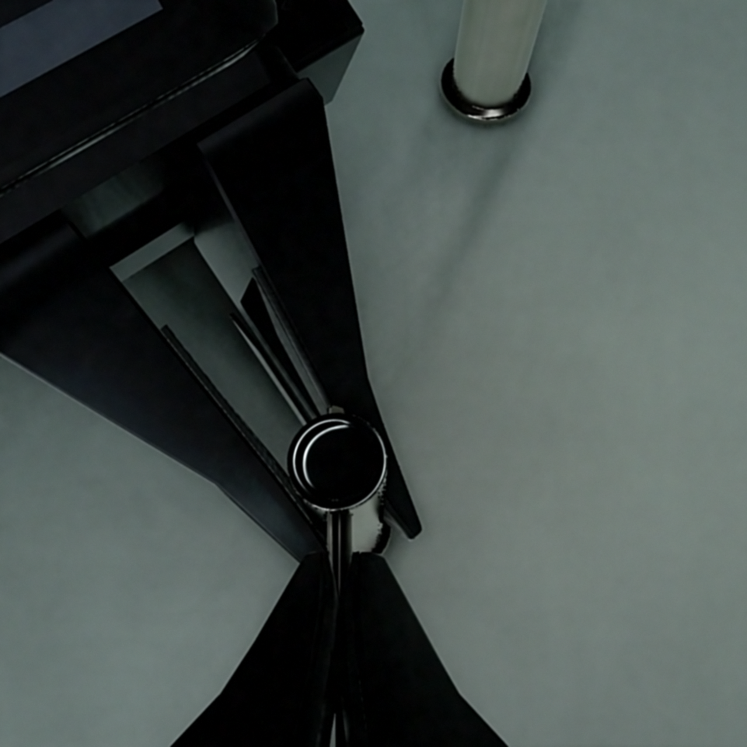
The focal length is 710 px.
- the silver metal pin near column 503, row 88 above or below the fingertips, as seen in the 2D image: above
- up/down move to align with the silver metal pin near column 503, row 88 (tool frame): 2.0 inches up
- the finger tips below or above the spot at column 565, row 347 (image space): below
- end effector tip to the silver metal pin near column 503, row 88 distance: 5.7 inches
